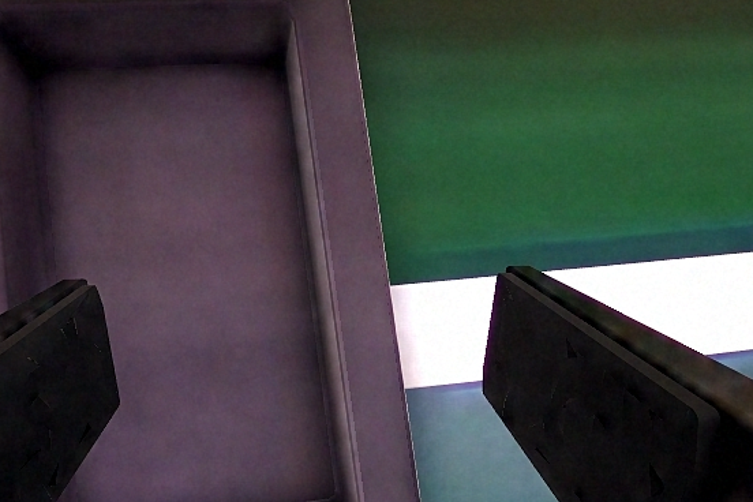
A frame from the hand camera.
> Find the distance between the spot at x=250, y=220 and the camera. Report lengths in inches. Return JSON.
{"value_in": 6.6}
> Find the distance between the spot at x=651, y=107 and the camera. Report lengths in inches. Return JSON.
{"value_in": 8.6}
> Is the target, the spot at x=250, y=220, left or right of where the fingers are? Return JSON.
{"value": "left"}
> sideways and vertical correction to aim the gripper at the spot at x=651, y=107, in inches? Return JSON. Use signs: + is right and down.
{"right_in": 6.6, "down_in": -1.8}
